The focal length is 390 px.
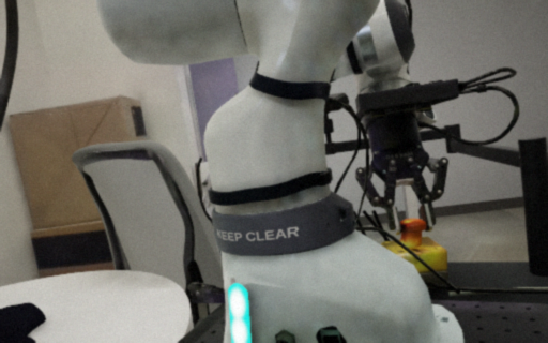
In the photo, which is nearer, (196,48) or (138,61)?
(196,48)

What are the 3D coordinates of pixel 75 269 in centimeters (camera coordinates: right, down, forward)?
(-91.1, 44.9, 179.8)

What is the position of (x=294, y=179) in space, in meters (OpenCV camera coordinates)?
(0.017, 0.007, 0.317)

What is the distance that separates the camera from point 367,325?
0.298 m

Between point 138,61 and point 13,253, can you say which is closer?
point 138,61

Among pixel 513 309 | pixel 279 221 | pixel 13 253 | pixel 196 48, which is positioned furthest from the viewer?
pixel 13 253

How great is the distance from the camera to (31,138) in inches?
69.99

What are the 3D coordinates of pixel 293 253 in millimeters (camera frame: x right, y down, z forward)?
(16, 66, 316)

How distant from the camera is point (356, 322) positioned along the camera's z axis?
0.299m

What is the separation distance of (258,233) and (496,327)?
0.287 m

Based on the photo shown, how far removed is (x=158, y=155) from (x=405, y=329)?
61.9 centimetres

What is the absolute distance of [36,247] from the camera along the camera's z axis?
1.794 meters

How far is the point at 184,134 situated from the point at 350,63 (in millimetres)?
1645

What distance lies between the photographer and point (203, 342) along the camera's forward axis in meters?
0.477

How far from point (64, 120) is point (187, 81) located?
629mm

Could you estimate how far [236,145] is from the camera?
0.320 metres

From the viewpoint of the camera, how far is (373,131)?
59.1cm

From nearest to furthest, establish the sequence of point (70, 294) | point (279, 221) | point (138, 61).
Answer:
point (279, 221) < point (138, 61) < point (70, 294)

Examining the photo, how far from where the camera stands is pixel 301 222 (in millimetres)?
318

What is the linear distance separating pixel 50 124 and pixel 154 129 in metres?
0.497

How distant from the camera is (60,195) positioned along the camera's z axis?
180.2 centimetres

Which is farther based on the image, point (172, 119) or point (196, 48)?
point (172, 119)

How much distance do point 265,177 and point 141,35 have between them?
15.7 centimetres
